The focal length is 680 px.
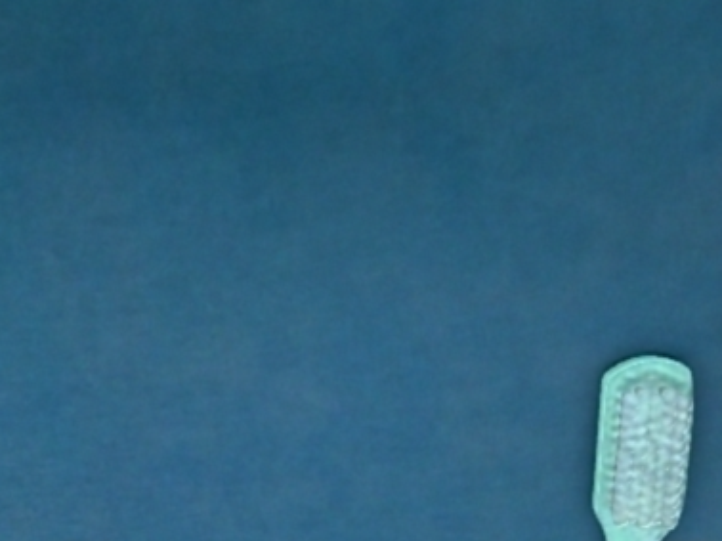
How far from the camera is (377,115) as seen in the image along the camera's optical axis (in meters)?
0.238

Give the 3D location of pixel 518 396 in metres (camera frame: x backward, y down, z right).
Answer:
(-0.270, 0.049, 0.062)

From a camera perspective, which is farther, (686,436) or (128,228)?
(686,436)

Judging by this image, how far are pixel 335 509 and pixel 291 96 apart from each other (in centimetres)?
16.5

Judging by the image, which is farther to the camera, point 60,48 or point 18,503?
point 18,503

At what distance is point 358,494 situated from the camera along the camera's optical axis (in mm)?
279

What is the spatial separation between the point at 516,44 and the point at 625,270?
93 millimetres

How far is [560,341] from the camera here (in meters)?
0.264

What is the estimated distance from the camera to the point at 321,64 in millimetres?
233

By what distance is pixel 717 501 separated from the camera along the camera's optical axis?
0.939 ft

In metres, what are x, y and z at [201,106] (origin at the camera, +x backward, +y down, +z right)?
(-0.235, -0.057, -0.056)

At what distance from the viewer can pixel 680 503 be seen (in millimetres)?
277

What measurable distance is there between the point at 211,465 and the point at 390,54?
0.172 meters

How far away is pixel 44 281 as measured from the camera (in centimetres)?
25.0

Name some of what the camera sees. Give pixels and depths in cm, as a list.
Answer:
- light green brush [633,440]: 25.9 cm

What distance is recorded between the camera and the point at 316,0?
0.227 metres

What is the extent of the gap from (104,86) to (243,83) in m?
0.048

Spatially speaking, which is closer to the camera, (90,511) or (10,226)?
(10,226)
